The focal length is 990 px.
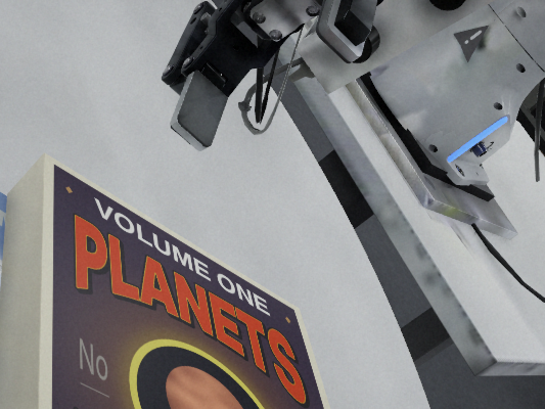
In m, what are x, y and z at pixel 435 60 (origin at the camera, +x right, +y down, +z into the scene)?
(0.167, -0.147, 1.018)

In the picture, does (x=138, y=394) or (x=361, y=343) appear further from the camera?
(x=361, y=343)

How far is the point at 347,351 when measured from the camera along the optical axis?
66.8 cm

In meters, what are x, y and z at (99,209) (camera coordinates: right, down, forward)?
(-0.060, 0.002, 0.346)

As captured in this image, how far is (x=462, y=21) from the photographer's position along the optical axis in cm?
101.8

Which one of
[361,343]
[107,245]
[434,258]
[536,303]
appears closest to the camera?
[107,245]

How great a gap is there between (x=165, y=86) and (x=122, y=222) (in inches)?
14.90

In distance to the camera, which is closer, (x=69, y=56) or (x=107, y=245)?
(x=107, y=245)

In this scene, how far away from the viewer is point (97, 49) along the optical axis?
663mm

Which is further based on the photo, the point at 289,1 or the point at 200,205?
the point at 200,205

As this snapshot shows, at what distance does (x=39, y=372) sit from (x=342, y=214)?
608 millimetres

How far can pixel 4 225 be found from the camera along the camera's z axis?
34.0 cm

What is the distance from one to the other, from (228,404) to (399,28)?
31.2 centimetres

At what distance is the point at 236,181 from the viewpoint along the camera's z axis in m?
0.709

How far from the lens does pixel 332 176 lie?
1.142 metres

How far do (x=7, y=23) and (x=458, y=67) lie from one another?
21.60 inches

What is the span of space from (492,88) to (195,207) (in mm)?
486

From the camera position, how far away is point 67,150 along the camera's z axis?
0.540 meters

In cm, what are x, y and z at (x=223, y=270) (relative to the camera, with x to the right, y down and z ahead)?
(-1.9, 2.6, 38.3)

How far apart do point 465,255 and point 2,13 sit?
1.829 feet

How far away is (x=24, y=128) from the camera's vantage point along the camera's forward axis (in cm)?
51.8

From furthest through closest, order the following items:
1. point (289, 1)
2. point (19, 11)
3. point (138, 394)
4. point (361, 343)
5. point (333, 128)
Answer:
point (333, 128) > point (361, 343) > point (19, 11) > point (289, 1) > point (138, 394)

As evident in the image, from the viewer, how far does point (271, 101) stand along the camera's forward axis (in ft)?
2.966
